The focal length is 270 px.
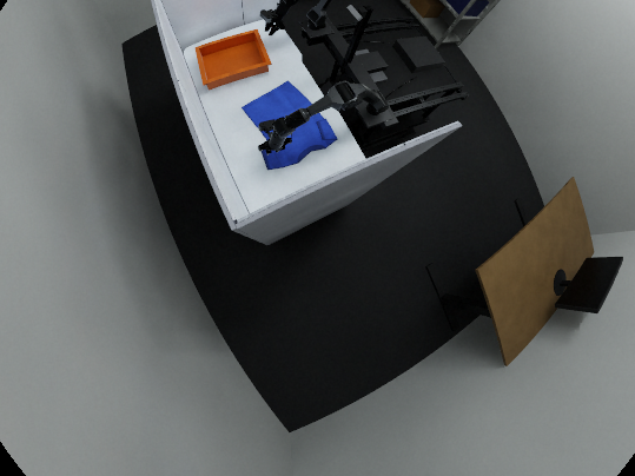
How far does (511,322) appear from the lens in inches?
50.97

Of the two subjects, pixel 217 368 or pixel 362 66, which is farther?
pixel 217 368

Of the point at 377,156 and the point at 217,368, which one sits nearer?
the point at 377,156

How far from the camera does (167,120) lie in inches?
70.01

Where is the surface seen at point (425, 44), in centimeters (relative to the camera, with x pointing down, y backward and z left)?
(-120.4, -125.7, -67.7)

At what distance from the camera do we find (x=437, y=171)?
2064 mm

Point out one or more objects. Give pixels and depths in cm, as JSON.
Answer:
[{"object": "tub", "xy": [226, 68], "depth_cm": 114.2}]

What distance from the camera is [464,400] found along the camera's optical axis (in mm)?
1280

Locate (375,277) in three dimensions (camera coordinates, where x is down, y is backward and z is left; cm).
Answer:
(29.5, -194.0, -42.8)

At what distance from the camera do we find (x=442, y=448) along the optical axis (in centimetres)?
102.4

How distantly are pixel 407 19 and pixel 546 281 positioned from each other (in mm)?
2049

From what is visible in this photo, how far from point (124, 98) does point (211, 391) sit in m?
2.240

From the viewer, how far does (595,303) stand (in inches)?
35.96

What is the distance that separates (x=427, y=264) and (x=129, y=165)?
7.529 ft

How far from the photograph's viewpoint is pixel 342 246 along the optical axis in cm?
191.8

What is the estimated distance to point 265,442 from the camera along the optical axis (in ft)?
4.285

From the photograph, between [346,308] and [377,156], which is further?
[346,308]

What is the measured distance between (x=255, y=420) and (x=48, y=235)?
4.967 feet
